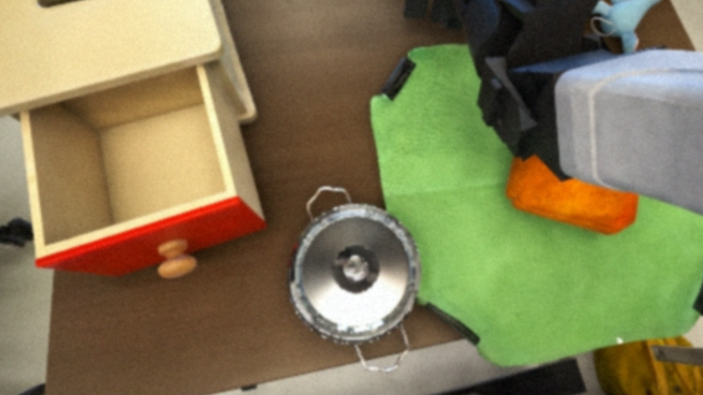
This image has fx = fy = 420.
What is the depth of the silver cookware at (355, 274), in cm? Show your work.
Actual size ≈ 9.8 cm
Endpoints: (355, 204), (355, 340)
Size in pixels = 340 − 204 = 136 px
Distance from the camera = focal length × actual size ÷ size in pixels = 420 × 9.8 ÷ 136 = 30.3 cm
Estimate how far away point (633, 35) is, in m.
0.433
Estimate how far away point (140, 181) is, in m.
0.342
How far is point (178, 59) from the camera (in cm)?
27.6
